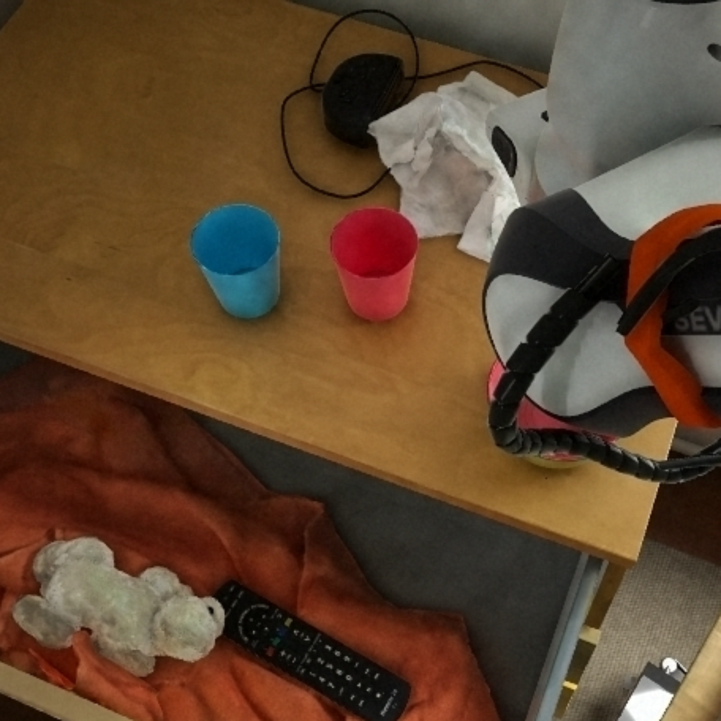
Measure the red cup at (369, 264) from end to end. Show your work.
Real span ~ 10.0 cm
Opposite edges: (359, 316), (381, 207)
Span in pixels = sqrt((381 - 359)**2 + (316 - 207)**2) = 111 px
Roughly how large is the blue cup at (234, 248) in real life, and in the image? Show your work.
Real span ~ 10.1 cm
Opposite edges: (234, 204), (234, 315)
Span in pixels = 315 - 204 = 111 px
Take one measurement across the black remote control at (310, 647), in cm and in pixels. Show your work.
Real span ~ 5.0 cm
Opposite edges: (294, 677), (321, 630)
Span in pixels = sqrt((321 - 294)**2 + (677 - 630)**2) = 54 px
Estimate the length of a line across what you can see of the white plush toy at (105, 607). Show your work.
Real span ~ 18.4 cm
Opposite edges: (34, 576), (208, 652)
Span in pixels = sqrt((208 - 34)**2 + (652 - 576)**2) = 190 px
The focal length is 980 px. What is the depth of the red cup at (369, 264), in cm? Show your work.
Depth = focal length * real span / span in pixels = 980 * 10.0 / 111 = 88.3 cm
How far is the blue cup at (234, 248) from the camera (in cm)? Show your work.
Depth = focal length * real span / span in pixels = 980 * 10.1 / 111 = 89.2 cm
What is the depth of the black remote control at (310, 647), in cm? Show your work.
Depth = focal length * real span / span in pixels = 980 * 5.0 / 54 = 90.7 cm
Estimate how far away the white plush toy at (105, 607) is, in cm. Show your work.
Depth = focal length * real span / span in pixels = 980 * 18.4 / 190 = 94.9 cm
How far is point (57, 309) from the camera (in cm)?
90.2
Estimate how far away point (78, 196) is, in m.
0.963
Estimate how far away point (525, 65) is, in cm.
110.6
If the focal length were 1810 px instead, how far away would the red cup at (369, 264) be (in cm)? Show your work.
Depth = focal length * real span / span in pixels = 1810 * 10.0 / 111 = 163.1 cm
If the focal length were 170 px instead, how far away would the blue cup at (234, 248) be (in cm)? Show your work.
Depth = focal length * real span / span in pixels = 170 * 10.1 / 111 = 15.5 cm
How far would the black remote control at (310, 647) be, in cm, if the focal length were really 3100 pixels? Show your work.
Depth = focal length * real span / span in pixels = 3100 * 5.0 / 54 = 287.0 cm
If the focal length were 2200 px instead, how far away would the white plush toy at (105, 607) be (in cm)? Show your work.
Depth = focal length * real span / span in pixels = 2200 * 18.4 / 190 = 213.1 cm
